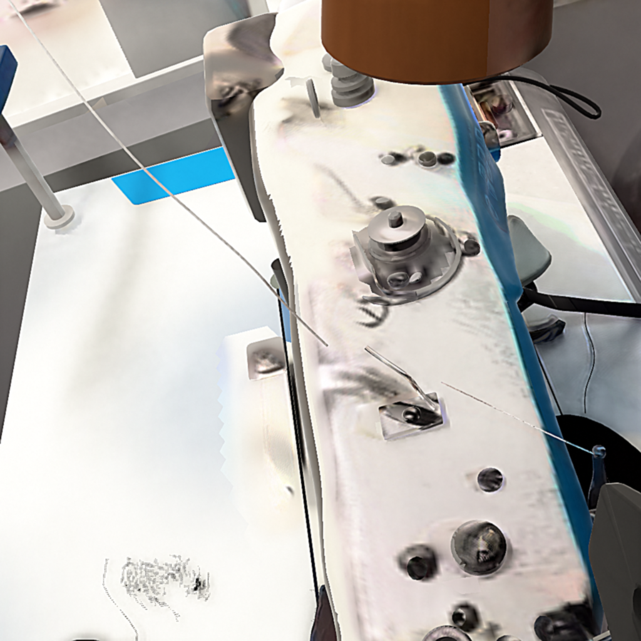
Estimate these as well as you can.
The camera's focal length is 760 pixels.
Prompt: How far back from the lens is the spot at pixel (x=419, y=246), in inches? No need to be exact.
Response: 13

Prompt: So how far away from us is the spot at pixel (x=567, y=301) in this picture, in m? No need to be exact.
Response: 0.50

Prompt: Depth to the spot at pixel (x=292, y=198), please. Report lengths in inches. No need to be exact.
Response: 15

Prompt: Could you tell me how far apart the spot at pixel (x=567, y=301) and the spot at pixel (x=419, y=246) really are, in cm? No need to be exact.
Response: 22

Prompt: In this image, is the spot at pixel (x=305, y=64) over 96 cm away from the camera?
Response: no

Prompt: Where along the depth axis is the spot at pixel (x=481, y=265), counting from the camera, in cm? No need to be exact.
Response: 32

